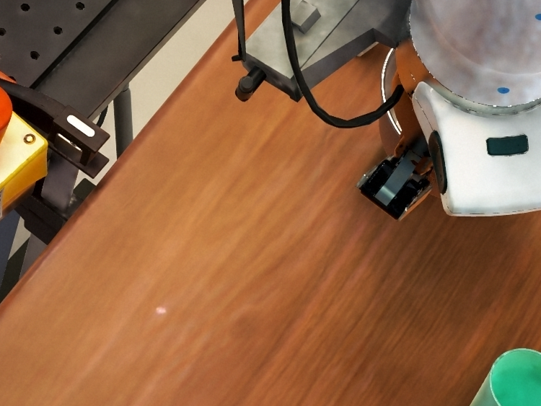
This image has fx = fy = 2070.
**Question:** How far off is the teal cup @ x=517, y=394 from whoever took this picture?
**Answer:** Around 4 feet.

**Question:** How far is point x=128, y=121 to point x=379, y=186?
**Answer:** ~3 feet

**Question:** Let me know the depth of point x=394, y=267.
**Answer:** Somewhere near 4 feet.

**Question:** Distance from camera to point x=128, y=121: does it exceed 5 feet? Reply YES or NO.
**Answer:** YES

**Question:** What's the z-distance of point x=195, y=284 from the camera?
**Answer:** Roughly 4 feet from the viewpoint.

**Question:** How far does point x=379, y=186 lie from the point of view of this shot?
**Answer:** Roughly 4 feet from the viewpoint.

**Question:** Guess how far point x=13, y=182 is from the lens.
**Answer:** It's roughly 4 feet from the lens.

